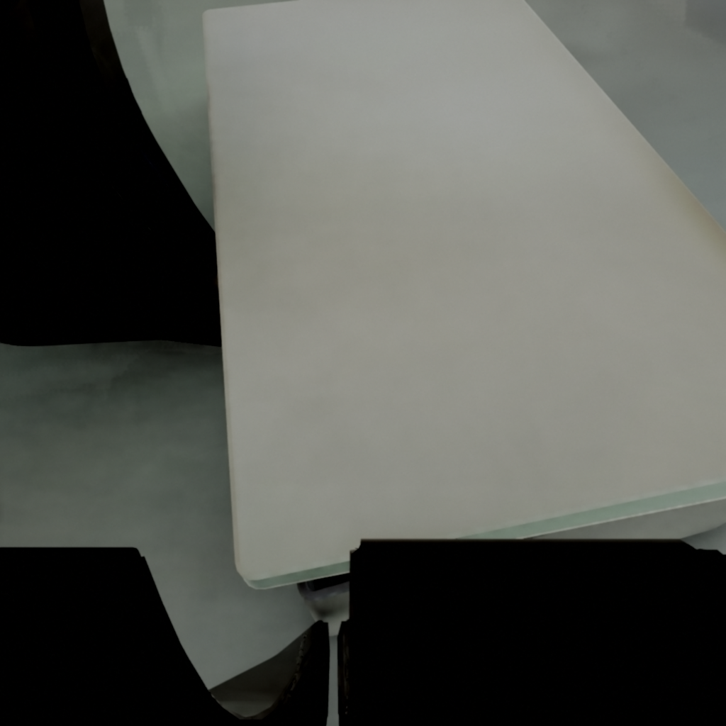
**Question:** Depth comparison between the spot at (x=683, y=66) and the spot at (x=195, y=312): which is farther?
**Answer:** the spot at (x=683, y=66)

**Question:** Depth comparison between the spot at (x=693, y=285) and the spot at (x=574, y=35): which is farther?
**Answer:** the spot at (x=574, y=35)

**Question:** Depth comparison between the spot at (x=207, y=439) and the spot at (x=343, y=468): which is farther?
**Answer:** the spot at (x=207, y=439)

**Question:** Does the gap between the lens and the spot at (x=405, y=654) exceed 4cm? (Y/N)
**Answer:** N

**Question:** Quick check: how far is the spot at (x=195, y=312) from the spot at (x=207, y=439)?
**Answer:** 4.9cm

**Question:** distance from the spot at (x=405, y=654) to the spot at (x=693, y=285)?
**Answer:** 14.8cm

